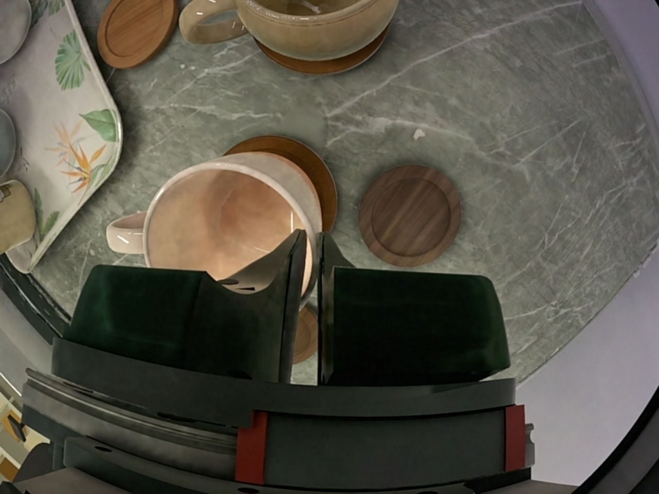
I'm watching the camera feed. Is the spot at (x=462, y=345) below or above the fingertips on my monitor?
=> Below
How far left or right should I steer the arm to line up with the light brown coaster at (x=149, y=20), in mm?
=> 160 millimetres left
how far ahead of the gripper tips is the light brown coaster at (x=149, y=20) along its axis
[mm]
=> Roughly 180 millimetres
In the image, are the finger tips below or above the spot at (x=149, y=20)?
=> Below
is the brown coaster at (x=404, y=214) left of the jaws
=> No
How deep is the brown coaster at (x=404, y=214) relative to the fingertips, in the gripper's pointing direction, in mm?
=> Roughly 73 millimetres
